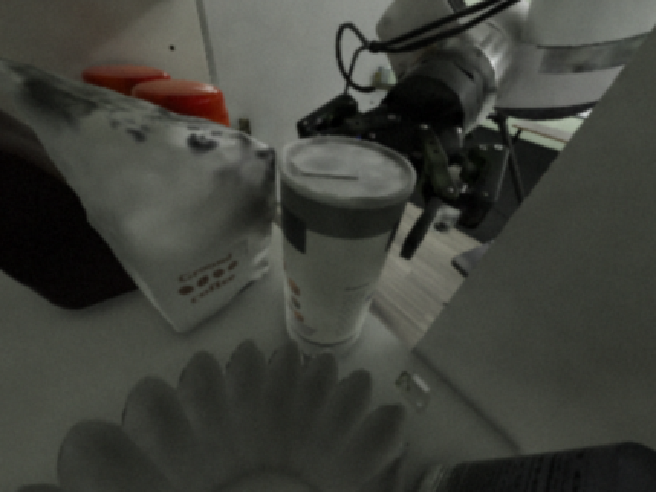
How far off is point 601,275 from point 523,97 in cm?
20.8

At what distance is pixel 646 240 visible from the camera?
90 mm

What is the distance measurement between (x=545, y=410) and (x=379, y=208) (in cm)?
18.3

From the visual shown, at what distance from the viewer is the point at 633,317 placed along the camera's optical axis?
0.103 meters

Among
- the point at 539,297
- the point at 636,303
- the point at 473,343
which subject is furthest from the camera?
the point at 473,343

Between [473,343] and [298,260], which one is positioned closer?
[298,260]

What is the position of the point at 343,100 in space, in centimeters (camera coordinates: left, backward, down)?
(-1.4, -19.1, -12.5)

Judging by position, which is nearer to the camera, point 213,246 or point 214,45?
point 213,246

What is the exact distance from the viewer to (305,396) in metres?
0.171

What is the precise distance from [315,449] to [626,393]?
17.9 centimetres

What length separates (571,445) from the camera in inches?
6.15

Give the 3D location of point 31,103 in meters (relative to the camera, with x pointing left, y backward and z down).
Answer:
(0.120, -0.100, -0.059)

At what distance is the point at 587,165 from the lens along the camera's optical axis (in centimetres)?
9.2

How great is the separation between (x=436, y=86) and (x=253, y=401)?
0.255 metres

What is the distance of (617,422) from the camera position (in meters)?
0.129

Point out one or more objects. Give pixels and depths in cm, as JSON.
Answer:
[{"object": "silver foil bag", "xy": [202, 176], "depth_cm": 14.7}]

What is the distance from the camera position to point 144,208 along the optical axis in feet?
0.448

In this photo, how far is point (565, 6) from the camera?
0.156 meters
